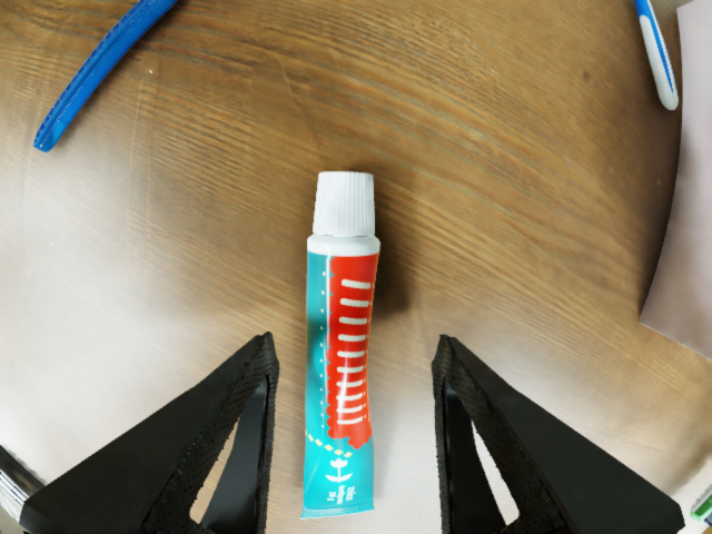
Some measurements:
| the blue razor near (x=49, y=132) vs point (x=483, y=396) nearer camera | point (x=483, y=396) |
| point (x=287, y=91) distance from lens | 9.4 centimeters |
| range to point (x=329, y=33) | 9.0 centimeters |
